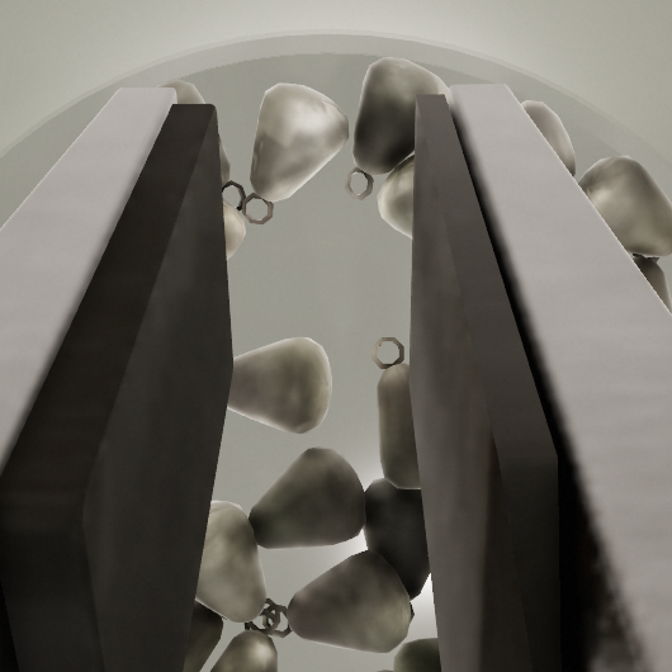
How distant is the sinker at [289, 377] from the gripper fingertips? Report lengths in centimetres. Distance is 2.0 cm.
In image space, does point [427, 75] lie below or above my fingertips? Point [427, 75] appears above the fingertips in the photo.
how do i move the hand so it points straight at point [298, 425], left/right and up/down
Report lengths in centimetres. Shift it 0.2 cm left and 2.2 cm down.
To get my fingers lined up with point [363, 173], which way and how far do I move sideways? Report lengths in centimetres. Close to 0.4 cm right.
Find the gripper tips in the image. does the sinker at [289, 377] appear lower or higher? In the image, the sinker at [289, 377] appears lower than the gripper tips.
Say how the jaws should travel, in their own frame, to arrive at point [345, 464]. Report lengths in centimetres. Move 0.2 cm right, 2.7 cm down and 0.7 cm forward.
